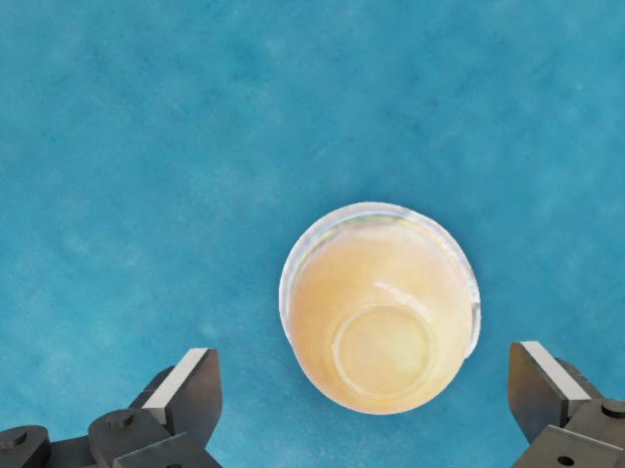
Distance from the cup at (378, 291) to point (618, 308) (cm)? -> 12.8
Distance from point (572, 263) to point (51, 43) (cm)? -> 24.1
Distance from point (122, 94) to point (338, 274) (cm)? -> 12.3
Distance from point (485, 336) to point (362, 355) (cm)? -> 8.4
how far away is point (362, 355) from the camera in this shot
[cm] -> 17.0
